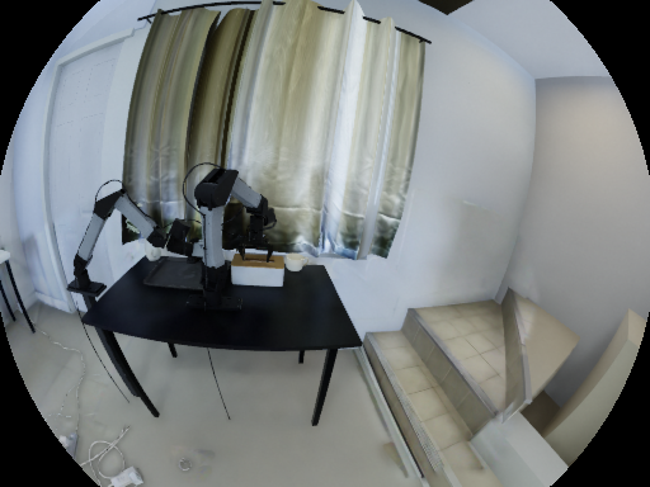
**Question:** Find the distance between pixel [243, 359] and the white tissue box at [263, 274]. In metres, please. Use a full sentence.
**Answer:** The direct distance between pixel [243, 359] and the white tissue box at [263, 274] works out to 0.823 meters.

**Question:** Quick one: depth of the white tissue box at [263, 274] (metres)? Use a full sentence.
**Answer:** The distance between the lens and the white tissue box at [263, 274] is 0.899 meters.

**Question:** From this vantage point, how far off is pixel [415, 474] (metres)? Tell me briefly.
**Answer:** The distance between the lens and pixel [415, 474] is 0.640 meters.

**Question:** What's the camera depth reading for pixel [210, 178] (metres)? Use a full sentence.
**Answer:** By my estimate, pixel [210, 178] is 0.601 meters from the camera.

**Question:** Report the point-to-point distance between pixel [415, 474] and pixel [295, 258]. In metres, please. Tell me briefly.
**Answer:** Going straight from pixel [415, 474] to pixel [295, 258] covers 1.321 meters.

**Question:** Pixel [243, 359] is how far from the camera (metres)? Tell me briefly.
**Answer:** Pixel [243, 359] lies at roughly 1.317 meters from the camera.

**Question:** I'm trying to figure out how much farther back pixel [218, 425] is than pixel [218, 306]. Any idea (metres)? Use a full sentence.
**Answer:** The distance from the camera to pixel [218, 425] minus the distance to pixel [218, 306] comes out to 0.130 meters.

**Question:** How far is pixel [236, 412] to pixel [210, 178] (metres)? Tell me briefly.
**Answer:** The distance from pixel [236, 412] to pixel [210, 178] is 1.161 meters.

